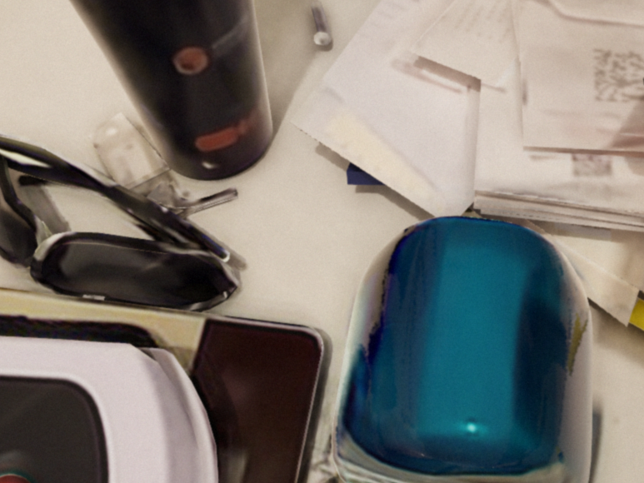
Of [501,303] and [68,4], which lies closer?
[501,303]

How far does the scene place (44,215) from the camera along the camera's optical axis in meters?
0.355

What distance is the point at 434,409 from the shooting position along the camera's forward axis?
224mm

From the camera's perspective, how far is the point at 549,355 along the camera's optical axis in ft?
0.765

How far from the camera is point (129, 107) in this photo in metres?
0.386

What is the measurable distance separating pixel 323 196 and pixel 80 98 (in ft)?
0.460

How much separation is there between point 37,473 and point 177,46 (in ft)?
0.502

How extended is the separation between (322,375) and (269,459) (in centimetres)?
4.7

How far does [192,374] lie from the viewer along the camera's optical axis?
0.928ft

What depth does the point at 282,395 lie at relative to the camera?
27.5 centimetres

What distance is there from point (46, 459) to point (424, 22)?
0.232 meters

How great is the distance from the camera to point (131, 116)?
0.383 m

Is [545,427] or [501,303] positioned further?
[501,303]

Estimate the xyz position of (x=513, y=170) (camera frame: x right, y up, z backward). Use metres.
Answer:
(0.069, 0.025, -0.270)

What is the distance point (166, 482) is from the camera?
22.4 cm

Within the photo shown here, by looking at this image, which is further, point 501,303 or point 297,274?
point 297,274

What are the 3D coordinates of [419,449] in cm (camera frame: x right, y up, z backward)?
(2.9, -6.2, -21.8)
